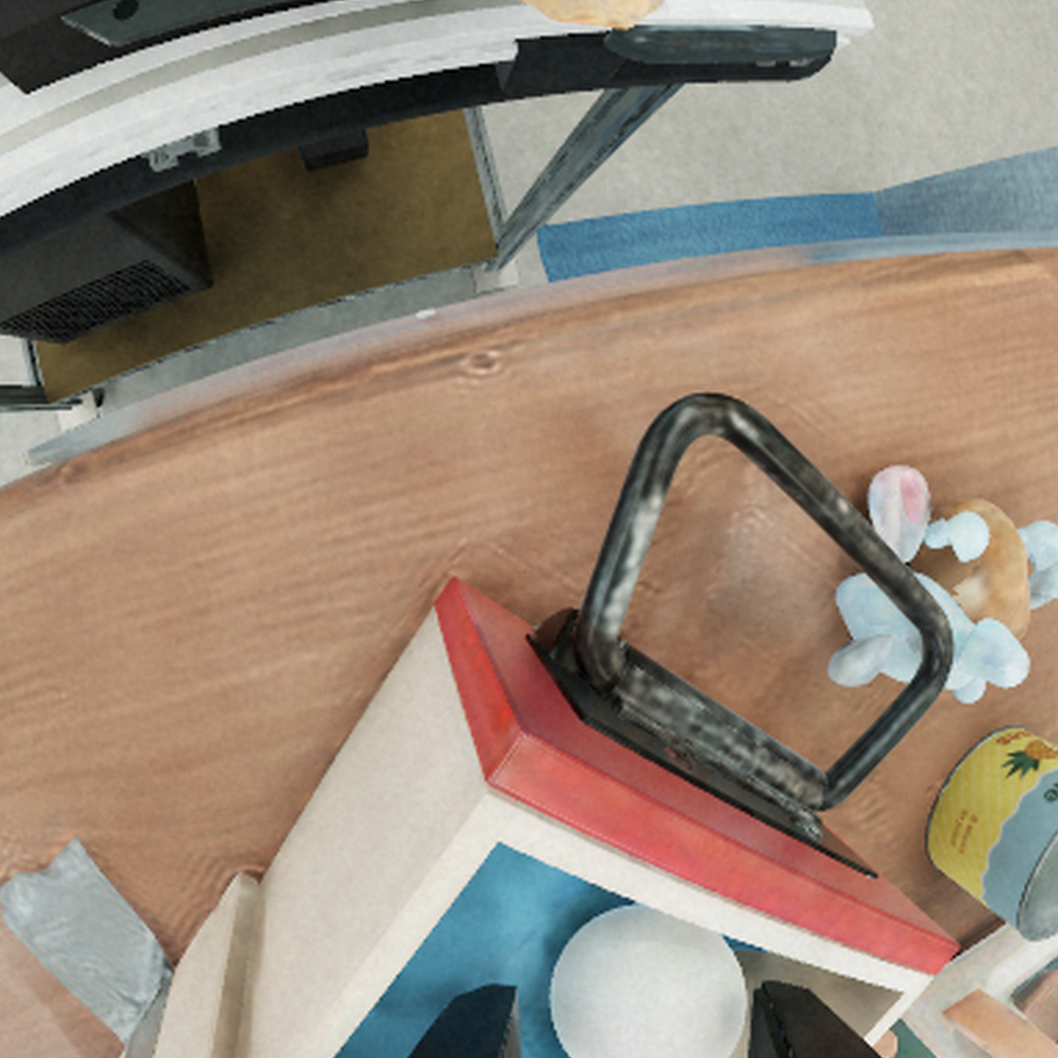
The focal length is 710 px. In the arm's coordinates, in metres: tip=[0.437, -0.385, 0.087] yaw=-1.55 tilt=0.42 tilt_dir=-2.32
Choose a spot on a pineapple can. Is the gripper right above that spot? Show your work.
Pineapple can: at (1001, 812)
Where the gripper would land: (592, 942)
Error right in the picture ≈ 0.144 m
Error up in the picture ≈ -0.009 m, ignoring height (the point only appears above the landing spot because of the viewpoint)
Picture right, in the arm's axes = (cos(yaw), sin(yaw)) = (cos(-1.55), sin(-1.55)) = (0.021, -1.000)
Picture up, in the arm's axes = (-sin(yaw), cos(yaw)) = (1.000, 0.021)
Move = error right × picture right + error up × picture up = 0.144 × (0.021, -1.000) + (-0.009) × (1.000, 0.021) = (-0.006, -0.144) m
Goal = tip + move = (0.437, -0.385) + (-0.006, -0.144) = (0.431, -0.529) m
Distance to move = √((-0.006)² + (-0.144)²) = 0.144 m
Lined up (within 0.02 m)? 0.144 ≥ 0.02, so no
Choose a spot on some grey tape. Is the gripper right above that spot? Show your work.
Grey tape: at (87, 918)
Where the gripper would land: (592, 942)
Error right in the picture ≈ -0.137 m
Error up in the picture ≈ -0.011 m, ignoring height (the point only appears above the landing spot because of the viewpoint)
Picture right, in the arm's axes = (cos(yaw), sin(yaw)) = (cos(-1.55), sin(-1.55)) = (0.021, -1.000)
Picture up, in the arm's axes = (-sin(yaw), cos(yaw)) = (1.000, 0.021)
Move = error right × picture right + error up × picture up = -0.137 × (0.021, -1.000) + (-0.011) × (1.000, 0.021) = (-0.014, 0.137) m
Goal = tip + move = (0.437, -0.385) + (-0.014, 0.137) = (0.423, -0.248) m
Distance to move = √((-0.014)² + 0.137²) = 0.138 m
Lined up (within 0.02 m)? 0.138 ≥ 0.02, so no
